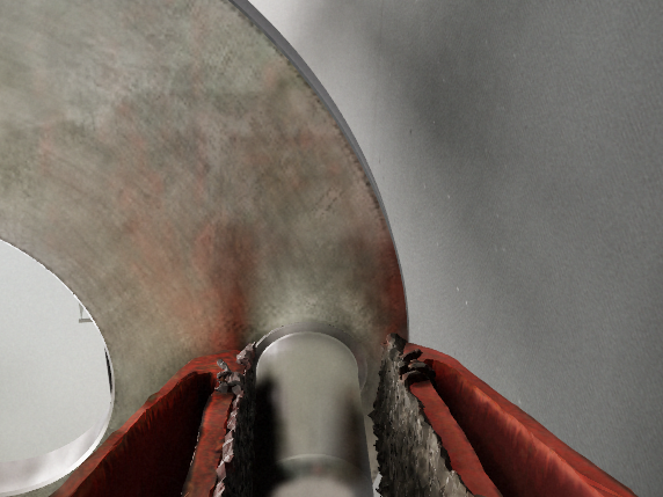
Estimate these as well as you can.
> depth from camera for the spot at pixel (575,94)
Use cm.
It's roughly 17.4 cm from the lens.
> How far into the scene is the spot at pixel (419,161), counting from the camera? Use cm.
It's 28.3 cm away.
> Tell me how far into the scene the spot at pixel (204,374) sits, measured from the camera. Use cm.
It's roughly 8.6 cm from the lens.
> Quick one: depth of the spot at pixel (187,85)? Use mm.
82 mm or so.
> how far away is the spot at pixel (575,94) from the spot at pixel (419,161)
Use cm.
About 11.2 cm apart.
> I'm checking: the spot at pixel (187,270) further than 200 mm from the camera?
No
